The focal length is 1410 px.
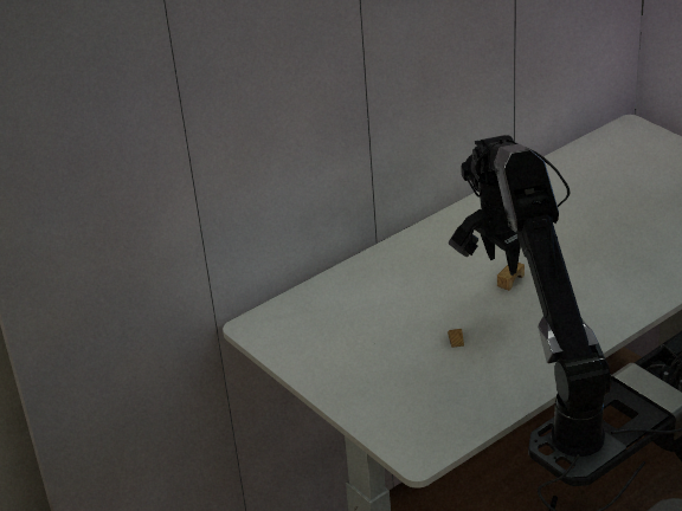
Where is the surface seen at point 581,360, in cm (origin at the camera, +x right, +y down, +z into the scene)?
(39.2, 17.0, 228.2)

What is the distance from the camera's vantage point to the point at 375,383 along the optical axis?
260.0 cm

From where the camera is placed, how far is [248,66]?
2.559 m

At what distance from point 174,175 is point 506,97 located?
832mm

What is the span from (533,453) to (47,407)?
2.936 ft

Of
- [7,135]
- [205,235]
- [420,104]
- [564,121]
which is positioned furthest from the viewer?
[564,121]

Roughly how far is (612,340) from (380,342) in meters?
0.440

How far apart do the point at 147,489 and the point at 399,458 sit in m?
0.665

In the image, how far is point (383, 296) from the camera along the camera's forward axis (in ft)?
9.238

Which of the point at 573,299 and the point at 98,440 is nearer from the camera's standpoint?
the point at 573,299

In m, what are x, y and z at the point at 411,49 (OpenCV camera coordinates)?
(0.140, -0.409, 2.790)

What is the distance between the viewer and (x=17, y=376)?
2.527m

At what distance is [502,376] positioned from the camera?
2.590m

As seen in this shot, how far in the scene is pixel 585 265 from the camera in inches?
112.20

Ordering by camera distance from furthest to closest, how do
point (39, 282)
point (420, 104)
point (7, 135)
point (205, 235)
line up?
point (420, 104) > point (205, 235) > point (39, 282) > point (7, 135)

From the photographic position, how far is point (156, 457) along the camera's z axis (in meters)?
2.843

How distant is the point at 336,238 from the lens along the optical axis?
114.02 inches

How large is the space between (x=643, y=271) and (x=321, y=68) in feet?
2.518

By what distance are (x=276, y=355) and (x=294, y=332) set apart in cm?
7.3

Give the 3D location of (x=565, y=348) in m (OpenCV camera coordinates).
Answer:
(0.366, 0.152, 2.292)

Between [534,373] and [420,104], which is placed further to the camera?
[420,104]

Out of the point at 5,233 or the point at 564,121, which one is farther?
the point at 564,121

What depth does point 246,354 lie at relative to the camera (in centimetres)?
271.2
